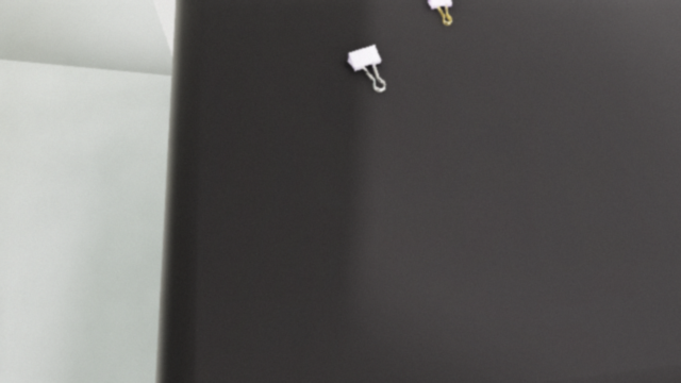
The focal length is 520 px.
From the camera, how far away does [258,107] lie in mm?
333

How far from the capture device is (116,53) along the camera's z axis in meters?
1.01

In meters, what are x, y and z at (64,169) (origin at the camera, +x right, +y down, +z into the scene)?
(-0.468, -0.037, 0.875)

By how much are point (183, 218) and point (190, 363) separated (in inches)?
3.21

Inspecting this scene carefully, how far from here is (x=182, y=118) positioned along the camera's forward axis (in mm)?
330

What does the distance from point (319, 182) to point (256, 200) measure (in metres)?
0.04

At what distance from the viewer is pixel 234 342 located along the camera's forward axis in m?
0.26

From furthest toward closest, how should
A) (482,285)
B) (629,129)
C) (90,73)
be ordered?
1. (90,73)
2. (629,129)
3. (482,285)

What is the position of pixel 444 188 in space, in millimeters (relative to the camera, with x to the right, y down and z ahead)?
(62, -2, 307)

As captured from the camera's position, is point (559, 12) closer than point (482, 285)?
No

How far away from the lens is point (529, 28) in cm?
37.8

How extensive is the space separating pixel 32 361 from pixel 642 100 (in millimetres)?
793

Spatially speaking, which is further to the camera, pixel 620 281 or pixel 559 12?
pixel 559 12

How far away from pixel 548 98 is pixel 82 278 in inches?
28.11

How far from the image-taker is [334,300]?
27.1cm

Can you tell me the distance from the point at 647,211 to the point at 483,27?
0.553ft

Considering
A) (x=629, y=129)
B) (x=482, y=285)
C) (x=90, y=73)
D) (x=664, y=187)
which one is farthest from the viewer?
(x=90, y=73)

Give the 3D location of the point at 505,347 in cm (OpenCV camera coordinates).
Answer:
(8.4, 7.9, 26.2)

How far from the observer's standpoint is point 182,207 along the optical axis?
0.30 metres

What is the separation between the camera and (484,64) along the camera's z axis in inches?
14.11

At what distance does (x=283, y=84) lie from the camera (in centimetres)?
34.3

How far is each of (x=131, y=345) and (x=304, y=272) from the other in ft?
1.85

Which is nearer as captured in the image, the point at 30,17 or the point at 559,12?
the point at 559,12
